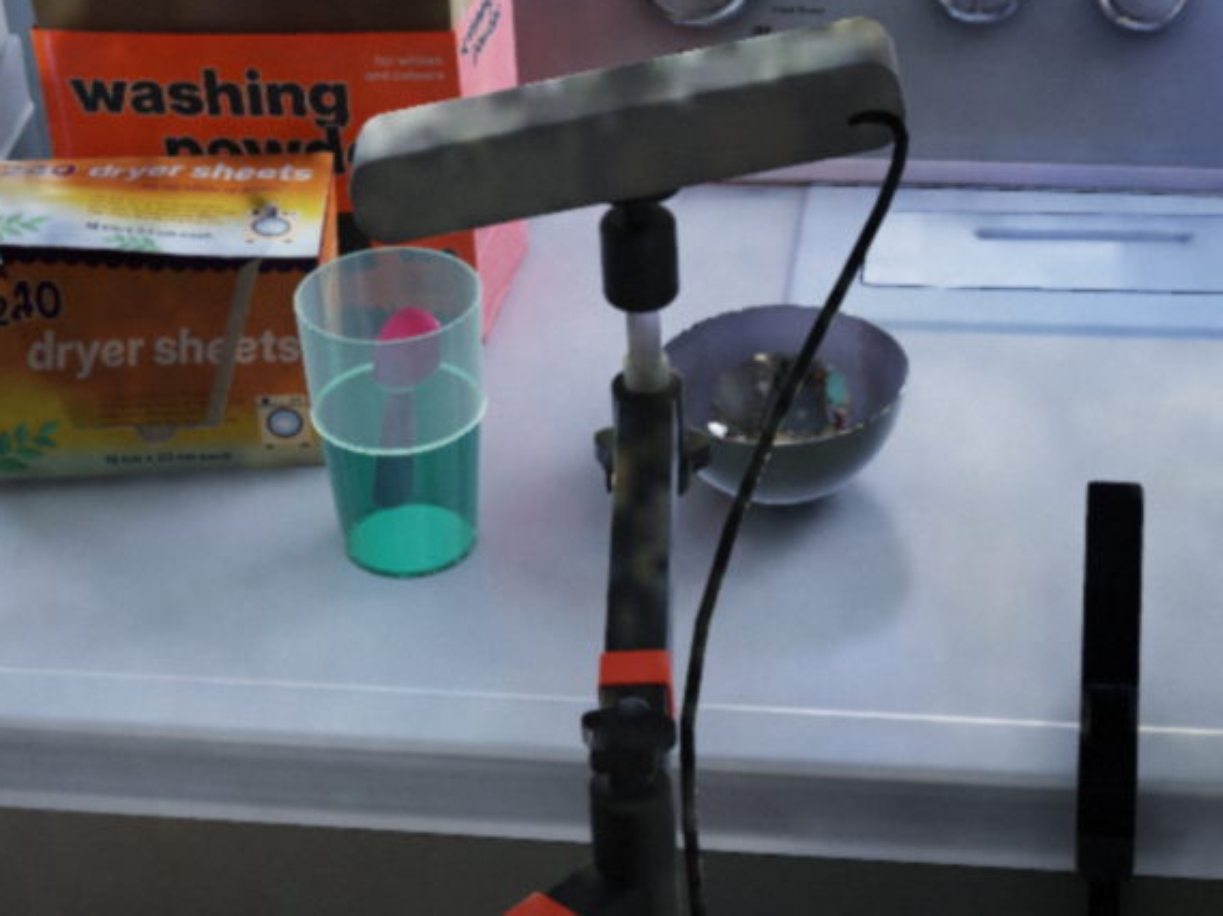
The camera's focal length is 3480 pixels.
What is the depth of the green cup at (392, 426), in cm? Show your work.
Actual size ≈ 15.6 cm
Edge pixels: (386, 247), (398, 578)
Size in pixels = √((398 - 386)² + (578 - 247)²) = 331 px
Distance from the camera = focal length × actual size / size in pixels = 3480 × 15.6 / 331 = 164.0 cm
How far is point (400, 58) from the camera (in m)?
1.739
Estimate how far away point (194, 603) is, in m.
1.641
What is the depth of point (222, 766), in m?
1.557
